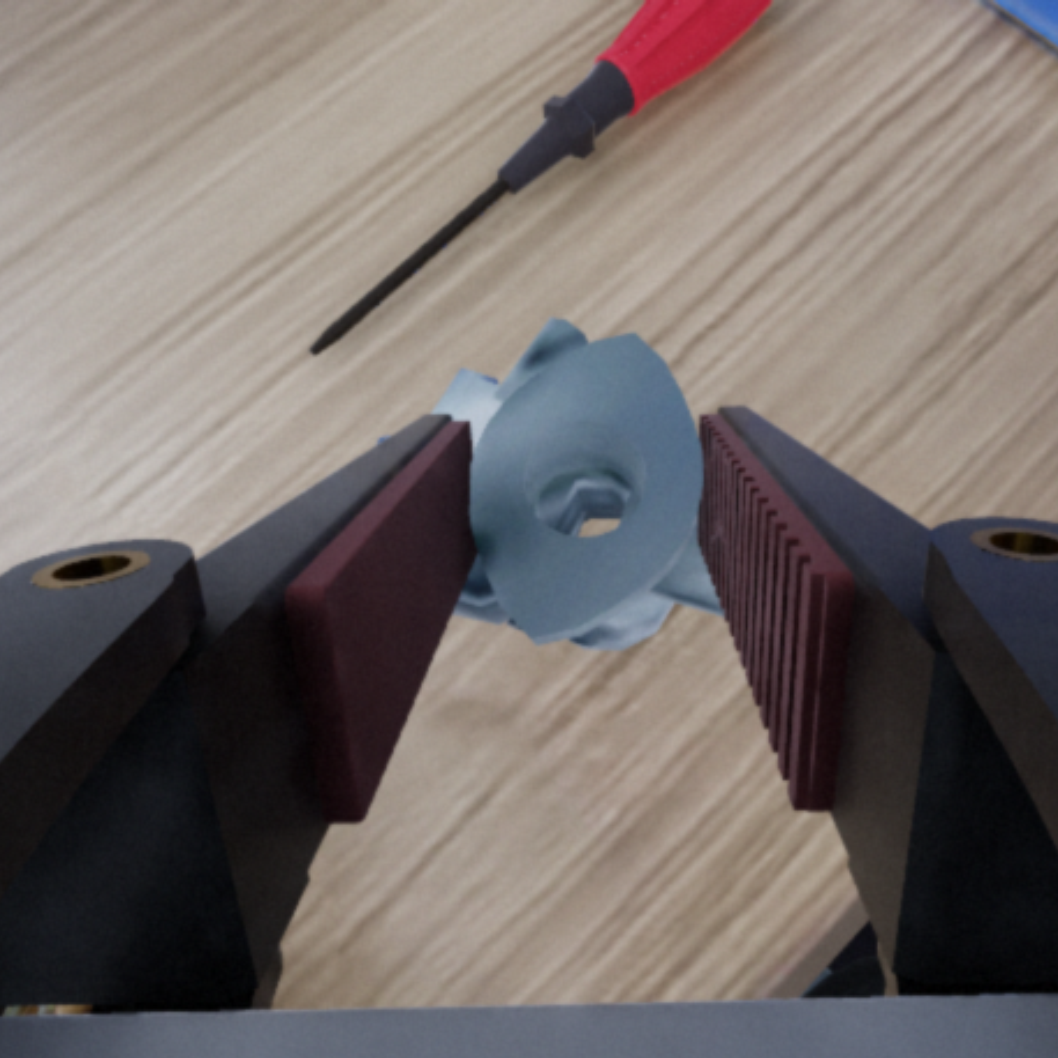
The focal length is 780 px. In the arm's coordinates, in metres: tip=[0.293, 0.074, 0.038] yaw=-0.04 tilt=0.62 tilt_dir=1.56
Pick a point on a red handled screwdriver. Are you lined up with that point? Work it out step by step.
Red handled screwdriver: at (586, 109)
Spot straight below the gripper: (602, 602)
Offset right in the image ≈ -0.001 m
Offset up in the image ≈ 0.146 m
Image right, in the arm's axes = (cos(yaw), sin(yaw)) = (cos(-0.04), sin(-0.04)) = (0.999, -0.040)
Image up, in the arm's axes = (-sin(yaw), cos(yaw)) = (0.040, 0.999)
Move = offset right × image right + offset up × image up = -0.001 × (0.999, -0.040) + 0.146 × (0.040, 0.999) = (0.005, 0.146) m
New position = tip + move = (0.293, 0.074) + (0.005, 0.146) = (0.298, 0.220) m
Distance to move = √(0.005² + 0.146²) = 0.146 m
Lined up (within 0.02 m)? 0.146 ≥ 0.02, so no
